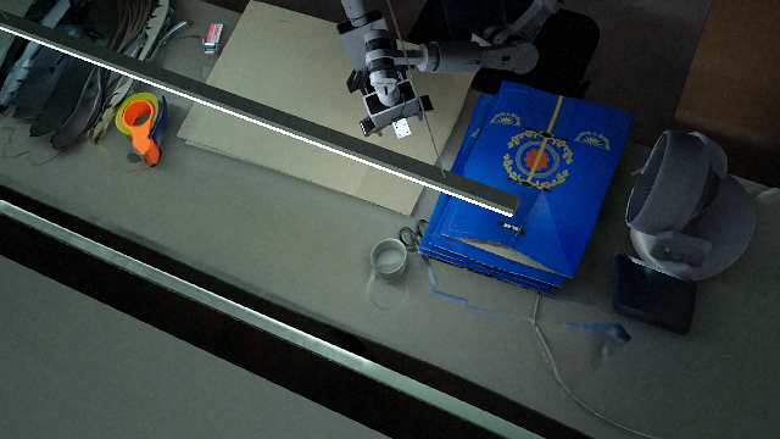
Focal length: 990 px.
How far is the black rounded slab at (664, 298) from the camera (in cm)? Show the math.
True span ≈ 16.2 cm
Edge pixels: (613, 281), (694, 309)
Apparent span = √((694 - 613)² + (309 - 281)²) = 86 px
Distance from the camera = focal length × true span / apparent span = 990 × 16.2 / 86 = 186.5 cm
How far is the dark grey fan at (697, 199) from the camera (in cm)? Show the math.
True span ≈ 25.5 cm
Edge pixels: (663, 269), (723, 150)
Apparent span = √((723 - 663)² + (269 - 150)²) = 133 px
Distance from the camera = focal length × true span / apparent span = 990 × 25.5 / 133 = 189.8 cm
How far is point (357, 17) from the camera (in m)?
1.937
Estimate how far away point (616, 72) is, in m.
3.019
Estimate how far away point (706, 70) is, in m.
2.542
